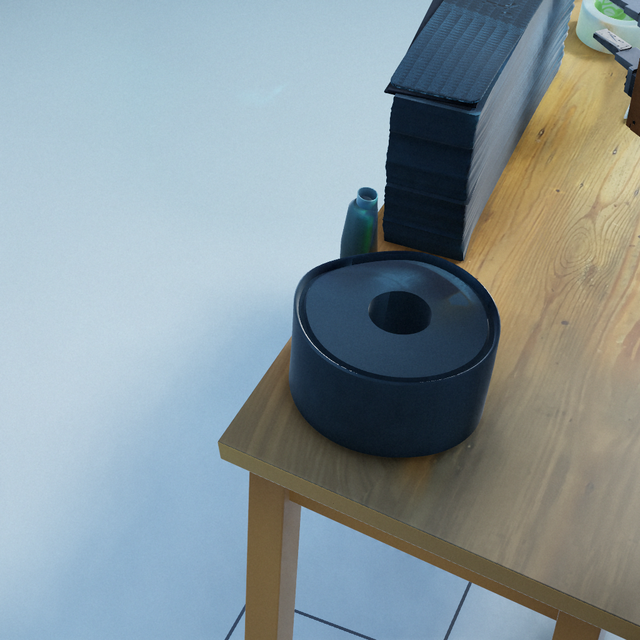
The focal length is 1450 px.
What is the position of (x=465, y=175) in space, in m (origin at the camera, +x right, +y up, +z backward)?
(0.150, 0.149, -1.497)

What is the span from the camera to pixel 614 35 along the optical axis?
140.1 cm

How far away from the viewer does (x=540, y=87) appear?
1782 mm

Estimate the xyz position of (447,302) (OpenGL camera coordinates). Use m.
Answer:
(0.121, 0.016, -1.371)

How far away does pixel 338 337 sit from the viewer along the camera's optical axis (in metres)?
1.326

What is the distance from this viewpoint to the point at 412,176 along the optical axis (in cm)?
152.0

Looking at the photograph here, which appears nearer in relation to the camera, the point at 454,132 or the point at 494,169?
the point at 454,132

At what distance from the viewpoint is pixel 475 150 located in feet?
4.911

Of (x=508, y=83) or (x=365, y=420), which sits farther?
(x=508, y=83)

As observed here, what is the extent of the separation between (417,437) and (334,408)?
0.265 ft

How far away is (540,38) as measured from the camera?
5.544 feet

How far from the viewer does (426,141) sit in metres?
1.492

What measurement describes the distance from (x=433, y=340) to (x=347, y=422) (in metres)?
0.110

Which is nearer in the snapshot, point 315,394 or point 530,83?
point 315,394

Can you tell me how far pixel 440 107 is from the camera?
4.757 ft

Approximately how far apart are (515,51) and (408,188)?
0.191 meters
